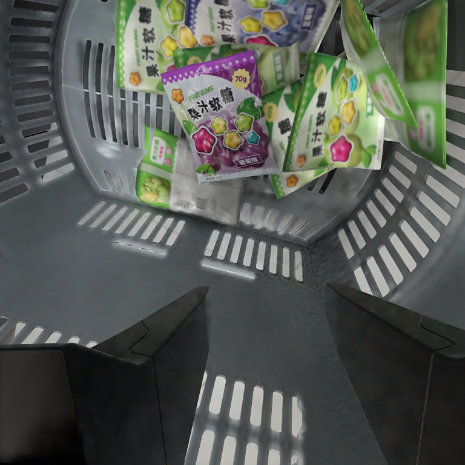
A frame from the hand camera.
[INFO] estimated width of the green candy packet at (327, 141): 8.8 centimeters
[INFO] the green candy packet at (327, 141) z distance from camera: 32.2 centimeters
